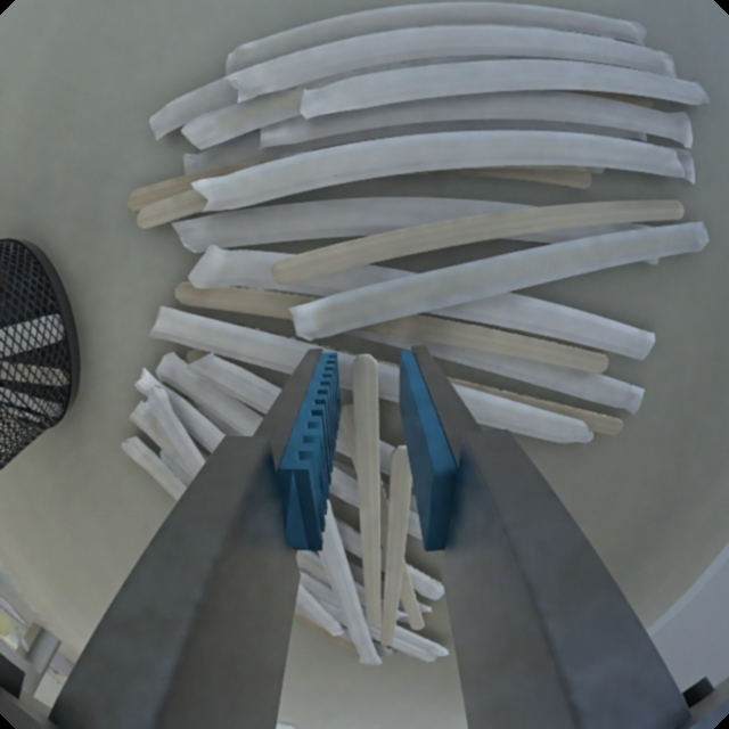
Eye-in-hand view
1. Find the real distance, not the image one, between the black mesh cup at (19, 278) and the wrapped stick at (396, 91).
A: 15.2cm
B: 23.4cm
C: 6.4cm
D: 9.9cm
A
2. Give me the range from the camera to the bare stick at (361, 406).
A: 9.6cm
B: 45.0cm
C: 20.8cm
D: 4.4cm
A
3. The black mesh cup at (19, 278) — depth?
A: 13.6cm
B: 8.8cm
B
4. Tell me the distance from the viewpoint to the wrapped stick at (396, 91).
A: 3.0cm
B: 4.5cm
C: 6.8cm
C
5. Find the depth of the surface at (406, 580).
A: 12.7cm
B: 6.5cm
A
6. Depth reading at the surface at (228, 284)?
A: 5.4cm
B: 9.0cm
B
